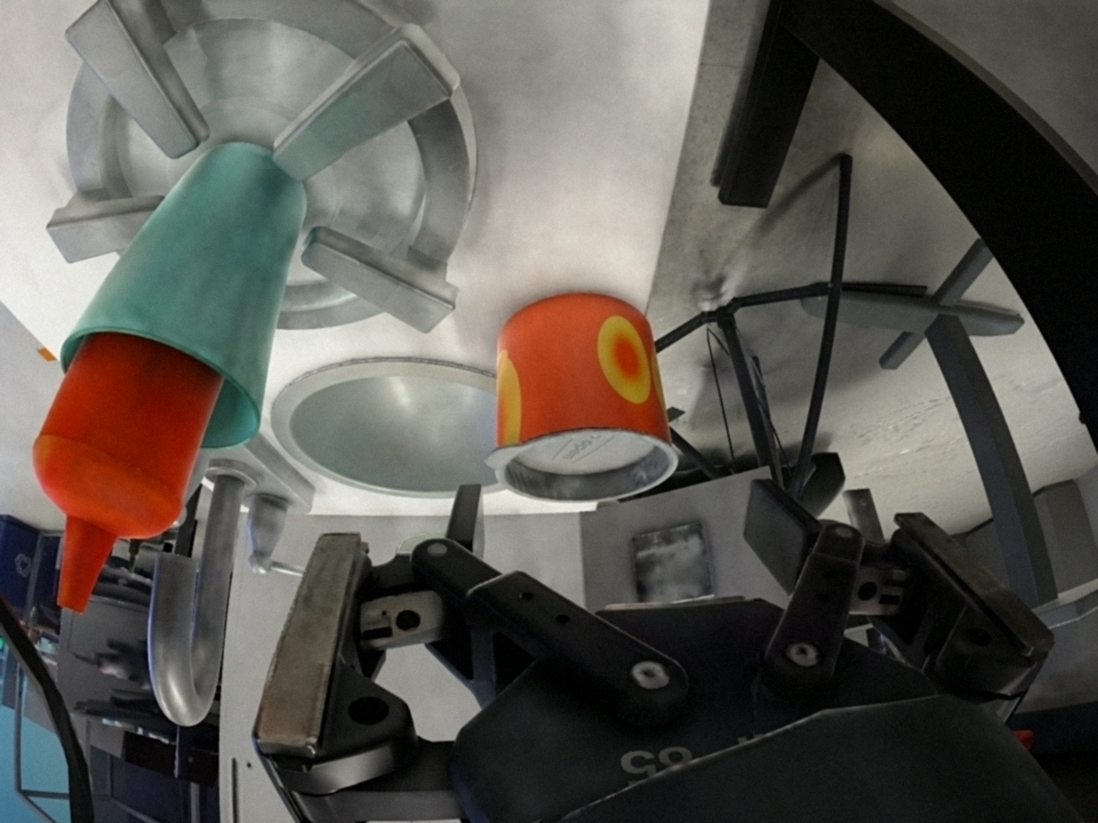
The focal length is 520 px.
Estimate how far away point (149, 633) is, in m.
0.156
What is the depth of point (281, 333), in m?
0.197
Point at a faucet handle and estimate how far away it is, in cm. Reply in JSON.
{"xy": [262, 522], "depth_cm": 30.4}
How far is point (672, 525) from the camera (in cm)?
58.3
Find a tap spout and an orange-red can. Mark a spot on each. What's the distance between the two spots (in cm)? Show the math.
Tap spout: pixel (186, 679), depth: about 16.1 cm
Orange-red can: pixel (559, 341), depth: about 17.7 cm
Offset across the image: about 20.5 cm
Depth offset = 17.7 - 16.1 = 1.6 cm
Total distance = sqrt(offset across the image^2 + depth offset^2) = sqrt(20.5^2 + 1.6^2) = 20.6 cm
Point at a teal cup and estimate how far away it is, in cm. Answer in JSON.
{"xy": [202, 264], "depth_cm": 8.5}
